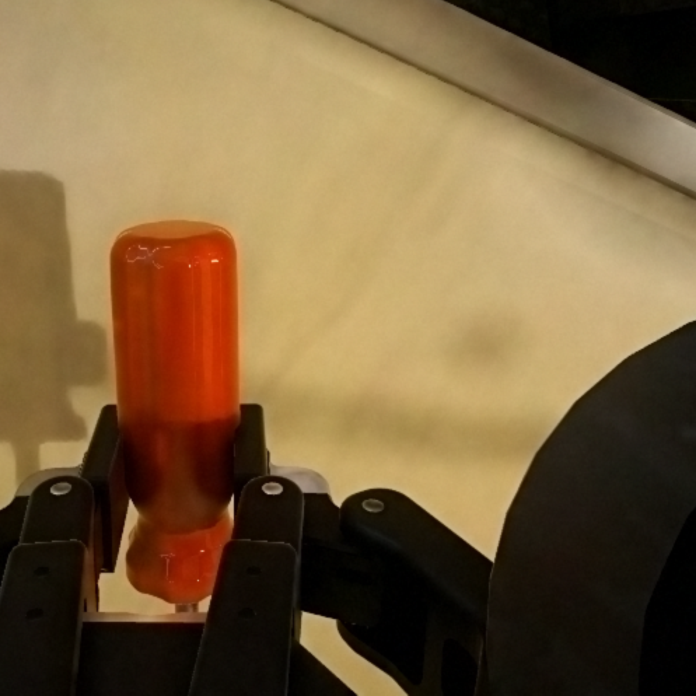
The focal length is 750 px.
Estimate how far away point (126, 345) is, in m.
0.160
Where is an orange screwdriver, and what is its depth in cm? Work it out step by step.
Pixel: (172, 532)
Edge pixels: (117, 417), (239, 414)
Apparent size = √((239 − 117)² + (417 − 414)²) = 122 px
True size ≈ 2.7 cm
Distance from the camera = focal length × true size ÷ apparent size = 750 × 2.7 ÷ 122 = 16.6 cm
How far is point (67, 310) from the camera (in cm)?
23.4
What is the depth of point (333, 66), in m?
0.219
